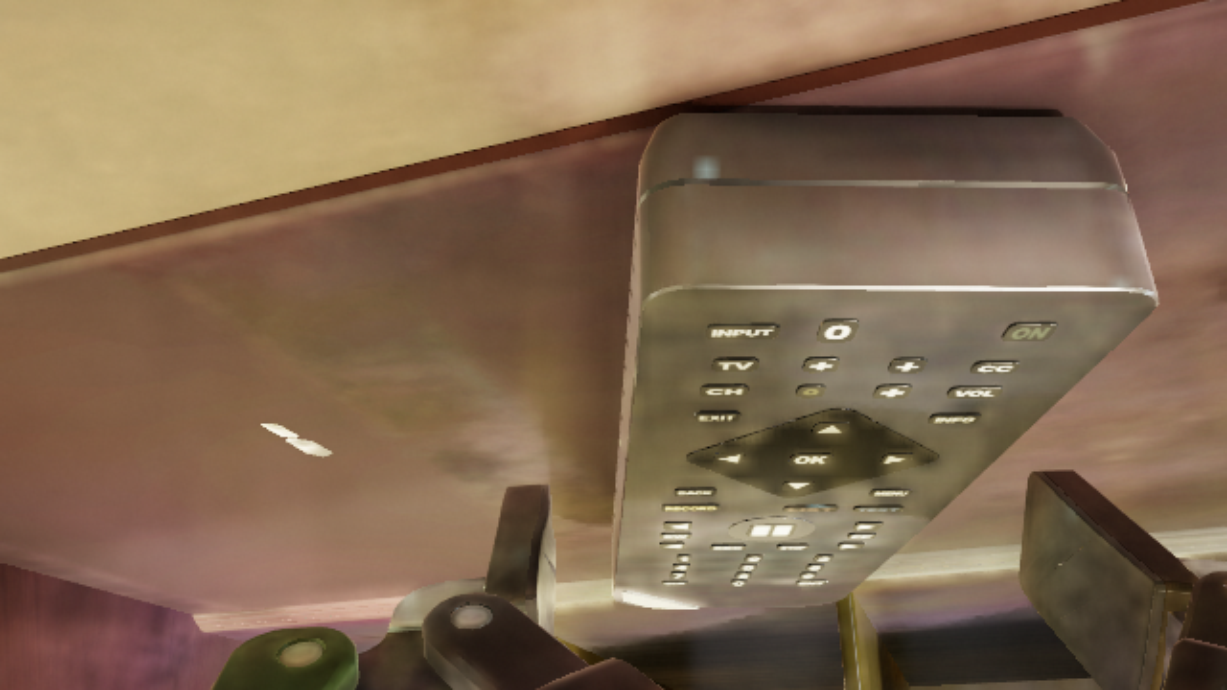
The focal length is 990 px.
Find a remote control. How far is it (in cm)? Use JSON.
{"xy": [760, 282], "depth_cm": 10.1}
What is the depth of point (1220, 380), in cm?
18.7
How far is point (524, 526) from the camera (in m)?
0.144
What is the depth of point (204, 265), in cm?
14.8
